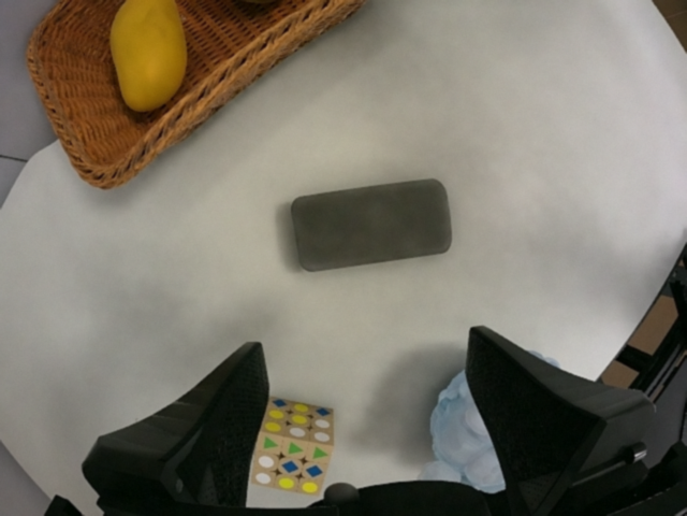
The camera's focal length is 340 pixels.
Check if the yellow mango near (141, 34) is closer to camera than point (288, 98).
[A] Yes [B] No
[A] Yes
Which lies at the greater depth: the wooden puzzle cube near (279, 450) or point (603, 125)?
[A] point (603, 125) [B] the wooden puzzle cube near (279, 450)
[A] point (603, 125)
Distance of point (115, 198) from the lens?
[A] 24.6cm [B] 43.6cm
[A] 24.6cm
Depth estimate for point (68, 450), please.
[A] 26.5cm [B] 18.6cm [C] 37.9cm
[A] 26.5cm
In terms of distance to the camera, which is greater: point (130, 511) or point (228, 170)?
[A] point (130, 511) [B] point (228, 170)
[B] point (228, 170)
Camera-to-point (136, 37) range?
[A] 9.9cm [B] 16.7cm
[B] 16.7cm
How far is the yellow mango near (141, 34) located from the wooden puzzle cube near (279, 450)?
[A] 31.4cm [B] 16.5cm
[A] 31.4cm
